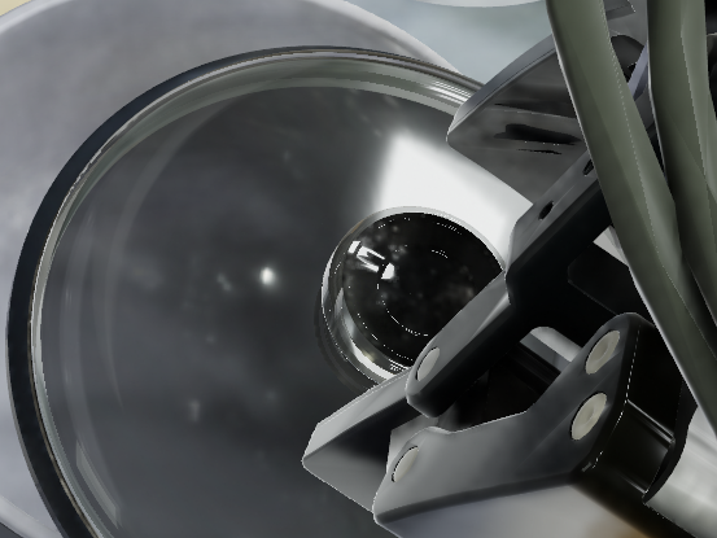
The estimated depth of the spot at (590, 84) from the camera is 19.4 cm.
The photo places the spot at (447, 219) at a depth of 38.1 cm.
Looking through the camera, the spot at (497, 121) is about 38.0 cm away.
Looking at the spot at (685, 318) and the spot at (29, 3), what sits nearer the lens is the spot at (685, 318).
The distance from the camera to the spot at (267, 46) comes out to 45.2 cm.
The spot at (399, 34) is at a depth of 44.0 cm.
